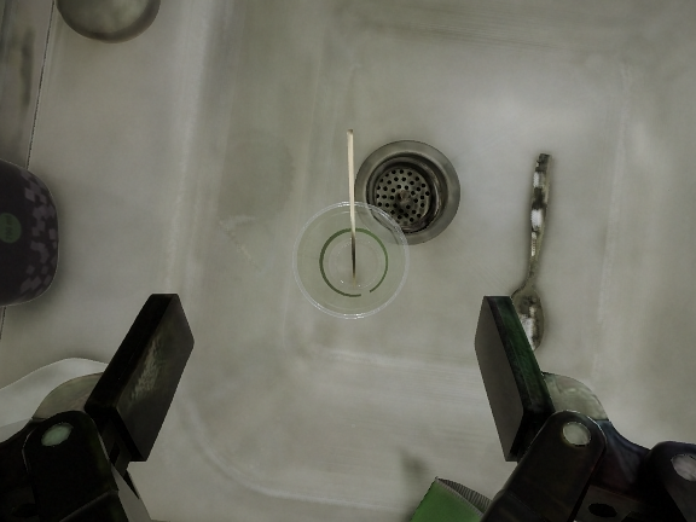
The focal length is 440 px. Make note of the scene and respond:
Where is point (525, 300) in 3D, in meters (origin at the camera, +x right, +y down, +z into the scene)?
(0.187, 0.041, 0.456)

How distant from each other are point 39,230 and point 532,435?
278mm

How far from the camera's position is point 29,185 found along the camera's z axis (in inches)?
10.26

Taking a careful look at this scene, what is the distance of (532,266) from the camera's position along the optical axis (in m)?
0.444

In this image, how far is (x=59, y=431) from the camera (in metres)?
0.089

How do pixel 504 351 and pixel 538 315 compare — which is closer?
pixel 504 351

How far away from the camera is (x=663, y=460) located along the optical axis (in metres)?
0.079

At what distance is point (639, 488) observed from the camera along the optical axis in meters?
0.081

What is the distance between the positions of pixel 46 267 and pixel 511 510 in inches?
11.17

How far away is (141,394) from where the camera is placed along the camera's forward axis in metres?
0.106

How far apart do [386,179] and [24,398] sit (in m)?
0.387

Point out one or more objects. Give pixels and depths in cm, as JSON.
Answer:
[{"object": "clear cup", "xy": [371, 294], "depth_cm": 41.3}, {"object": "wooden stick", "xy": [351, 185], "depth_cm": 33.4}, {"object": "metal spoon", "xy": [534, 315], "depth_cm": 45.1}]

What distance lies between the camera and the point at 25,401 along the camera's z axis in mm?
214

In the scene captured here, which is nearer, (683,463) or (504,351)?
(683,463)

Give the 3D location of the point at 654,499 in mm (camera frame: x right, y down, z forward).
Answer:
(57, 44, 79)

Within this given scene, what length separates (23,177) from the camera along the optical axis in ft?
0.850

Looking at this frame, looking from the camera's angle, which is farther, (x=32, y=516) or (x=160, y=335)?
(x=160, y=335)
